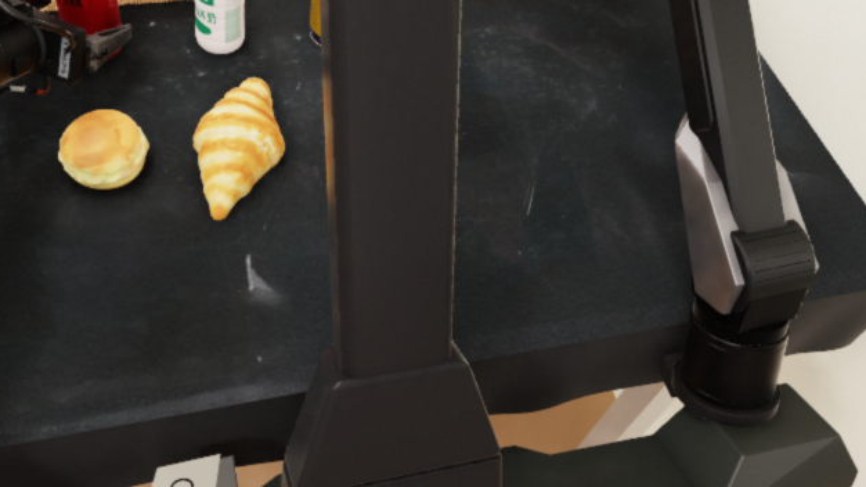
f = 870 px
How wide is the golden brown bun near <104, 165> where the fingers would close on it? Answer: 2.7 inches
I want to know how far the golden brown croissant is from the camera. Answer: 30.4 inches
